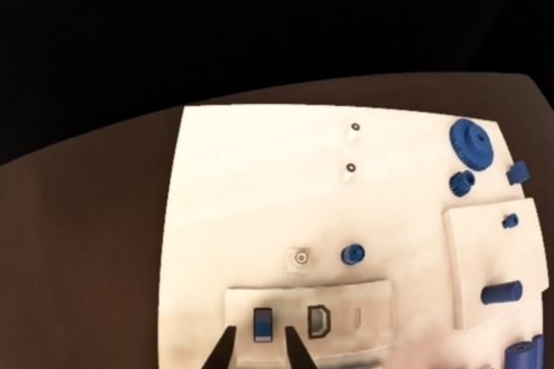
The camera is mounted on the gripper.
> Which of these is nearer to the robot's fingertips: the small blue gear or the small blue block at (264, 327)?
the small blue block
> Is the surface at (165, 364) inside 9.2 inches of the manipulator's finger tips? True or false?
true
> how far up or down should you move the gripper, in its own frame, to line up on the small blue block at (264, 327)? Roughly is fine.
down: 1 inch
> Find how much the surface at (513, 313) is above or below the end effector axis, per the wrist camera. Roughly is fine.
down: 3 inches
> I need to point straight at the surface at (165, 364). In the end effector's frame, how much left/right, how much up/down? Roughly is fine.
left: 3 inches / down: 3 inches
